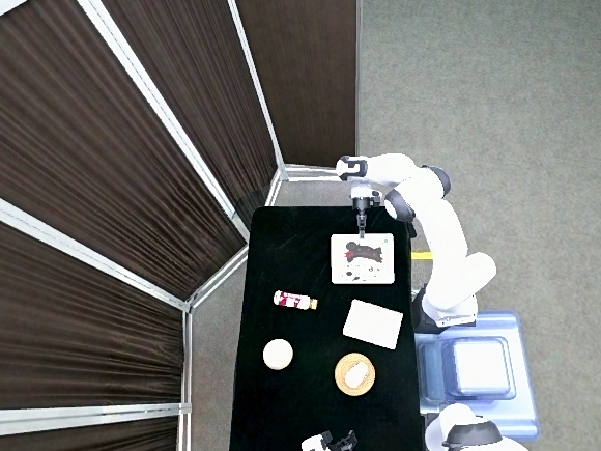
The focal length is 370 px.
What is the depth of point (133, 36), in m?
1.042
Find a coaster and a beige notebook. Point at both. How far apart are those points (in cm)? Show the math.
Coaster: at (339, 374), depth ≈ 143.5 cm
Beige notebook: at (371, 321), depth ≈ 150.9 cm
Difference in the image plane ≈ 23.1 cm
Depth difference = 150.9 - 143.5 = 7.4 cm
Total distance = sqrt(difference in the image plane^2 + depth difference^2) = sqrt(23.1^2 + 7.4^2) = 24.3 cm
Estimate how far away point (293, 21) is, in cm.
151.2
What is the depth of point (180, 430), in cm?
193.6
